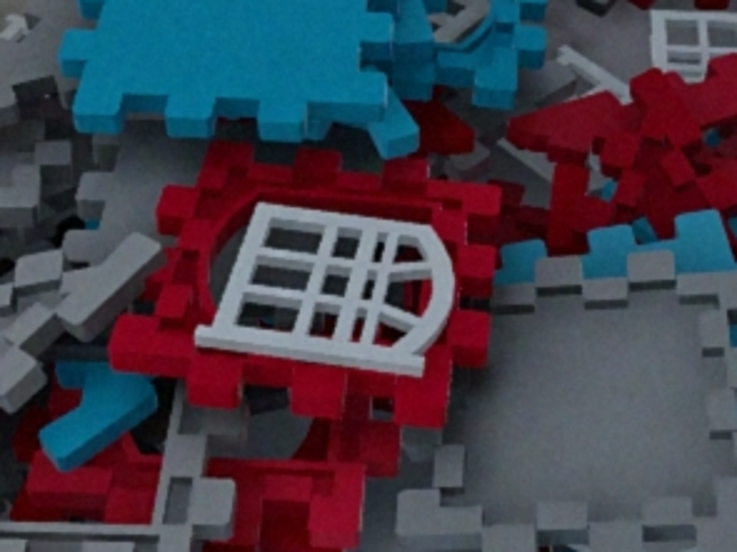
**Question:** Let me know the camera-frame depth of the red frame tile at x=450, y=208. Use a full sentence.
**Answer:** Judging by eye, the red frame tile at x=450, y=208 is 0.246 m from the camera.

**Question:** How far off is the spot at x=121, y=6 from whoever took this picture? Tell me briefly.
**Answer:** The depth of the spot at x=121, y=6 is 0.257 m.

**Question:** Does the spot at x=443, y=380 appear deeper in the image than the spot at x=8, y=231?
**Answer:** nope

